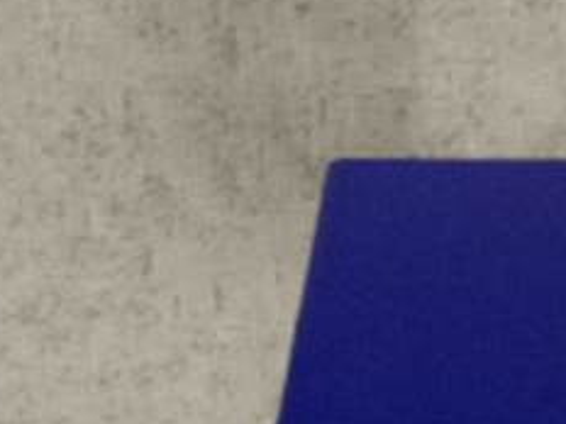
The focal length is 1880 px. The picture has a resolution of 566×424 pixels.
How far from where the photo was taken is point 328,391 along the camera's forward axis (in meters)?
0.147

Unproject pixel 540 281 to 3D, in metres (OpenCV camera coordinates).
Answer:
(0.023, 0.006, 0.164)

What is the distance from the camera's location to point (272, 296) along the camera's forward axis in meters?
0.244

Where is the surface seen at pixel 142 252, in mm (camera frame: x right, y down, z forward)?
(-18, 5, 243)

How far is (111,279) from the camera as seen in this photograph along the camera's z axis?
0.803ft

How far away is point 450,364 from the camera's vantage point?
15.0 cm

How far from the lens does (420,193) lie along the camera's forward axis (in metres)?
0.184

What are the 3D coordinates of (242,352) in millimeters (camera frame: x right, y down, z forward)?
(-5, 18, 247)

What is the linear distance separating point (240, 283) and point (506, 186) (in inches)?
2.58

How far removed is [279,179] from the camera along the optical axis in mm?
237

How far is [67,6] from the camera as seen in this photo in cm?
23.1

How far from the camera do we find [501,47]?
22.8cm

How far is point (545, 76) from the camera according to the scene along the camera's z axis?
229 millimetres
